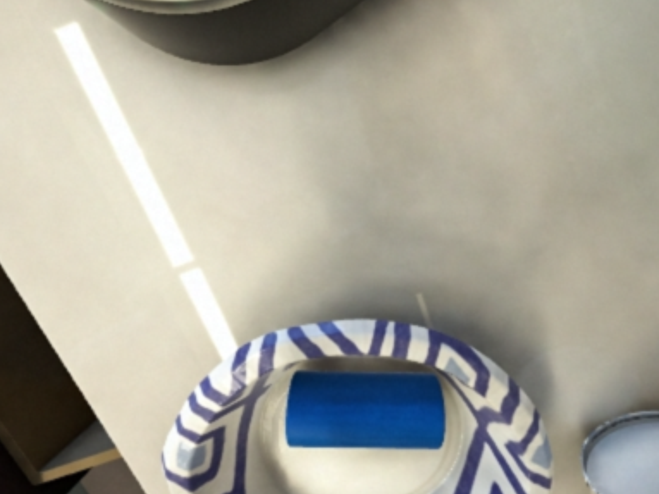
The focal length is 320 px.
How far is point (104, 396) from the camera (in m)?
0.15
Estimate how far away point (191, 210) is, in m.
0.13
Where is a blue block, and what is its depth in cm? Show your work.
Location: (377, 401)
Opposite edges: (285, 408), (445, 411)
Span in the image = sqrt((445 - 285)^2 + (411 - 408)^2) = 160 px
Actual span: about 6.1 cm
Depth = focal length * actual span / span in the image = 320 * 6.1 / 160 = 12.2 cm
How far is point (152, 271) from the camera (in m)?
0.14
